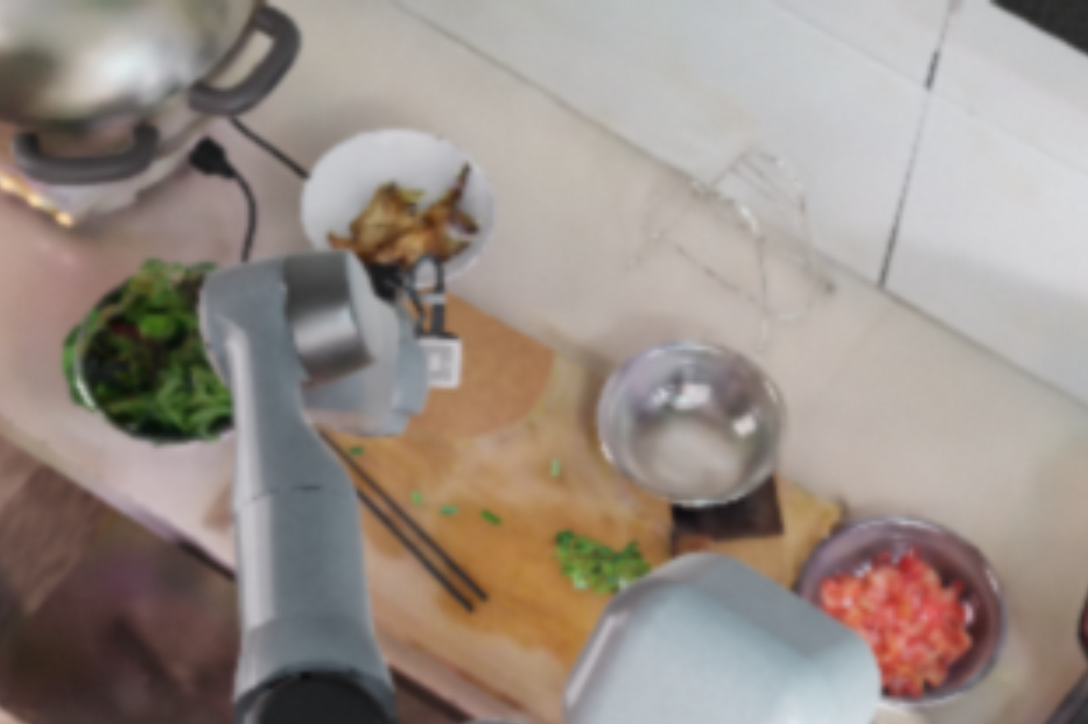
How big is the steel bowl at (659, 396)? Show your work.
Physical size ≈ 16.7 cm
Edges: (598, 421), (790, 421)
Size in the image = 790 - 598 = 192 px
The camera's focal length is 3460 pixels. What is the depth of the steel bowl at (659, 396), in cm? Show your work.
Depth = focal length · physical size / size in the image = 3460 · 16.7 / 192 = 300.9 cm
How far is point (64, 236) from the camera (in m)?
3.158
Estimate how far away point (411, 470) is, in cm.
301.6
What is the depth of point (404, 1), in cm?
329.8
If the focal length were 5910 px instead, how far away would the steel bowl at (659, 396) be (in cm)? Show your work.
Depth = focal length · physical size / size in the image = 5910 · 16.7 / 192 = 514.0 cm
